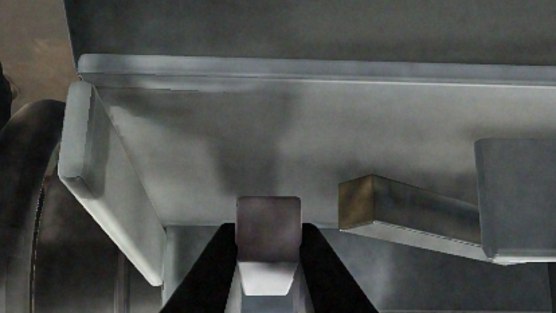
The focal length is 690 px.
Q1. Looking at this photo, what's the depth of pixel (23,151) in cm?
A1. 23.6 cm.

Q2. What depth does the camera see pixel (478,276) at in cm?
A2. It's 18.2 cm away.

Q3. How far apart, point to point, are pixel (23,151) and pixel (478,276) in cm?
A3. Close to 15.4 cm.

